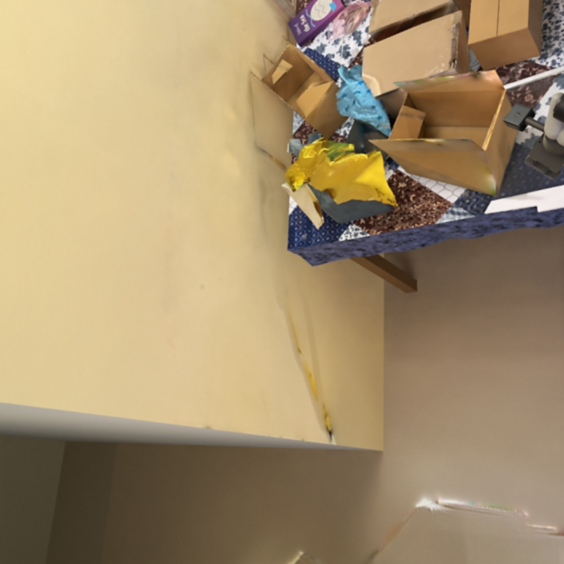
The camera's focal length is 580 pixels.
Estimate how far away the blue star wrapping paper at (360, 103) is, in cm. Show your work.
Real span ≈ 11.2 cm
Edges: (341, 114), (373, 96)
Span in pixels = sqrt((373 - 341)^2 + (114 - 96)^2) = 37 px
Distance = focal length * real span / span in pixels = 580 * 11.2 / 37 = 175.6 cm
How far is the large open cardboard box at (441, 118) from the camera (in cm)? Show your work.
Real span ≈ 31.3 cm
Edges: (401, 108), (516, 138)
Span in pixels = sqrt((516 - 401)^2 + (138 - 108)^2) = 119 px
Distance = focal length * real span / span in pixels = 580 * 31.3 / 119 = 152.6 cm
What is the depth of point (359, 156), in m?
1.67
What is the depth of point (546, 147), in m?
1.09
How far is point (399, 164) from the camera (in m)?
1.67
